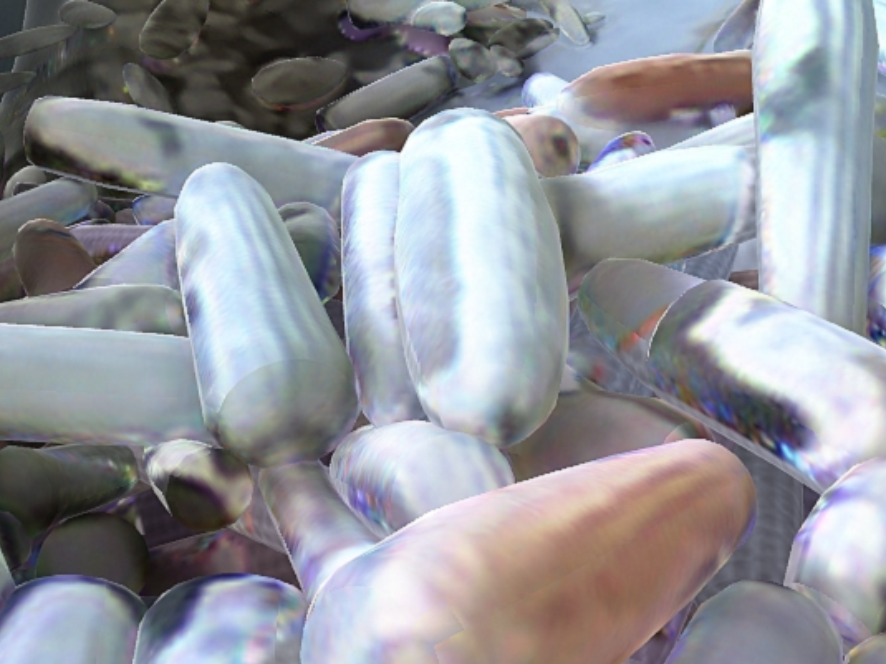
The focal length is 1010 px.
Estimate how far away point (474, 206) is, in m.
0.297
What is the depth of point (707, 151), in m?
0.365
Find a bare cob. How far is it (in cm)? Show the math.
Pixel: (461, 232)
Opposite edges: (396, 289), (564, 268)
Apparent span = √((564 − 396)² + (289 − 268)²) = 169 px
Real span ≈ 4.9 cm
Depth = focal length × real span / apparent span = 1010 × 4.9 / 169 = 29.3 cm
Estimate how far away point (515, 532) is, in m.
0.165
